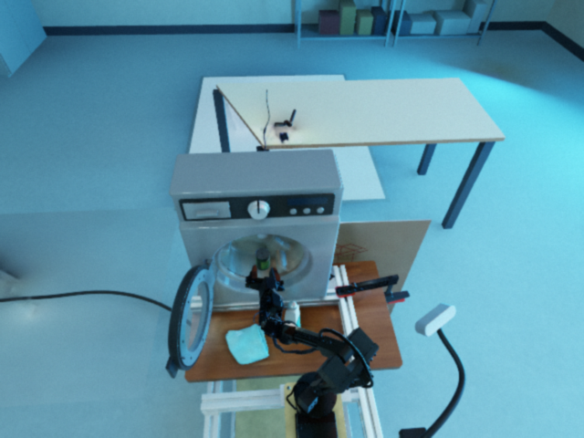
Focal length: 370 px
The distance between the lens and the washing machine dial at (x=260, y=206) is 83.2 cm.
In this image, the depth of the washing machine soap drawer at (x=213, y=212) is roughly 83.9 cm.
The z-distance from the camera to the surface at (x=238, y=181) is 83.5 cm.
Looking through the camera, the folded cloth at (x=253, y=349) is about 105.9 cm away.
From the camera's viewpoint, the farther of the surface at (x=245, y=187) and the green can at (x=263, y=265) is the green can at (x=263, y=265).
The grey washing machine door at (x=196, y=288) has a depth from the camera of 88.7 cm.
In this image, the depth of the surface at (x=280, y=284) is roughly 94.5 cm.
